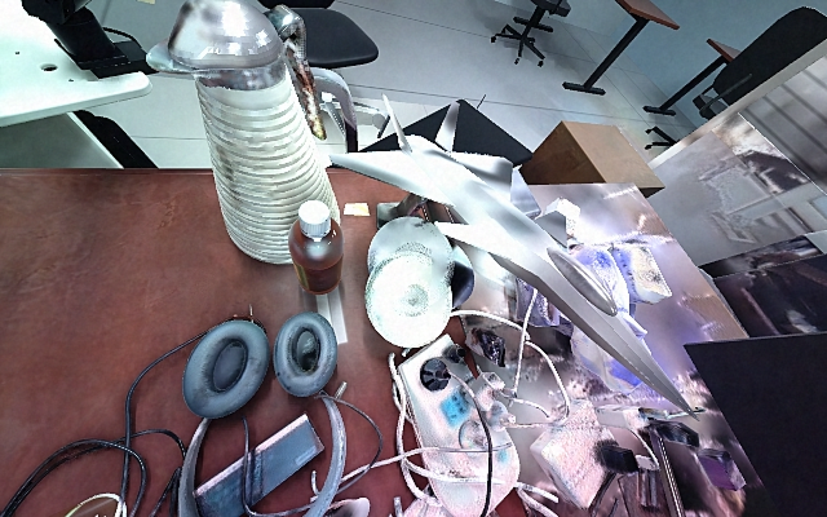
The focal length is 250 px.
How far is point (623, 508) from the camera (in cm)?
36.0
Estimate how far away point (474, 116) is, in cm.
112.4
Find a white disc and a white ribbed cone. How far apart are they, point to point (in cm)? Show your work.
White disc: at (414, 292), depth ≈ 31.4 cm
White ribbed cone: at (279, 142), depth ≈ 23.9 cm
Difference across the image ≈ 20.1 cm
Depth difference = 31.4 - 23.9 = 7.5 cm
Straight-line distance = sqrt(difference across the image^2 + depth difference^2) = sqrt(20.1^2 + 7.5^2) = 21.5 cm
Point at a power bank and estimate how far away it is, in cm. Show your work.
Position in the image: (274, 465)
Edge pixels: (262, 440), (290, 476)
Size in pixels = sqrt((290 - 262)^2 + (476 - 440)^2) = 46 px
Actual size ≈ 4.6 cm
Depth = focal length * actual size / size in pixels = 250 * 4.6 / 46 = 25.0 cm
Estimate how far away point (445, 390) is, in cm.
32.8
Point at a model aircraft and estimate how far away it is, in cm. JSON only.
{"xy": [492, 213], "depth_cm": 20.2}
